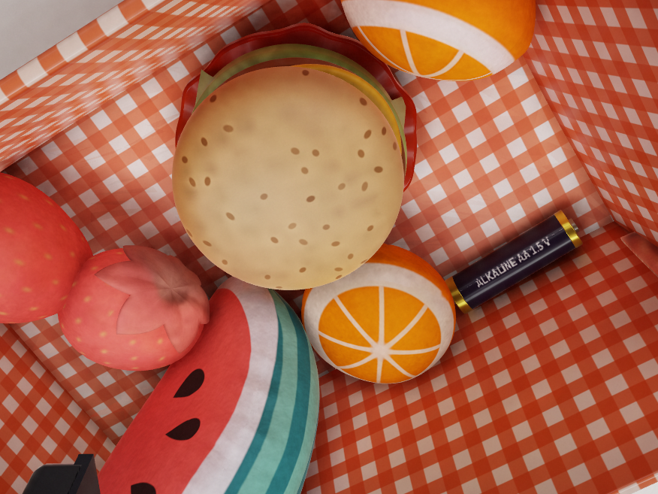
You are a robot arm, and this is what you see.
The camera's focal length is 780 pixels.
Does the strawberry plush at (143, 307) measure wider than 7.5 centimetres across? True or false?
False.
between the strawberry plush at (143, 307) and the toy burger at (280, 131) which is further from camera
The strawberry plush.
